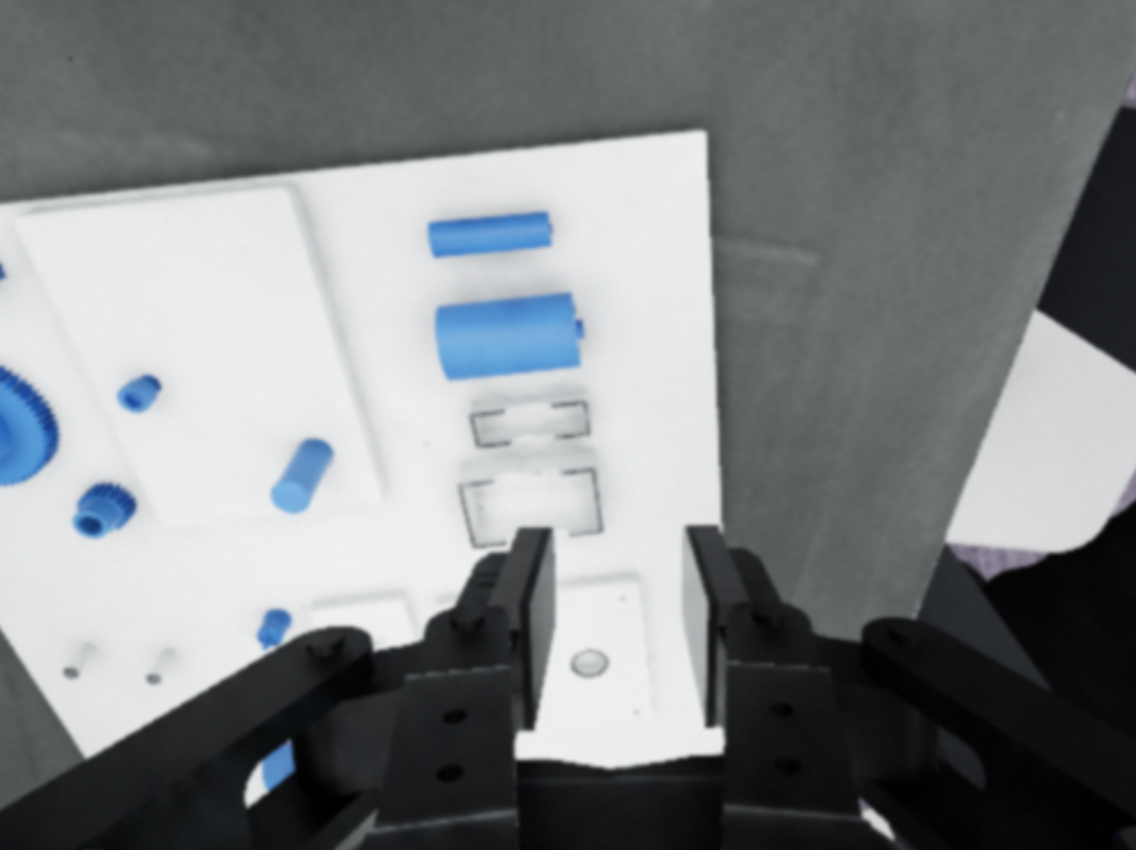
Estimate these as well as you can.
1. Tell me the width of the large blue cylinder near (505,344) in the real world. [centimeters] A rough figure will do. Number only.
3
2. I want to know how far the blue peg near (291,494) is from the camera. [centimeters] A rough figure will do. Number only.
32
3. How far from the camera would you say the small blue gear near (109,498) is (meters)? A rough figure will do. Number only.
0.36
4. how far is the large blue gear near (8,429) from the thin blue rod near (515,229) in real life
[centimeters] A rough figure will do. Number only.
24
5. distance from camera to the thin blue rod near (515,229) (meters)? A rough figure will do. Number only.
0.31
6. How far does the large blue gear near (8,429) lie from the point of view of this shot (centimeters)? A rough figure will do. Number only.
34
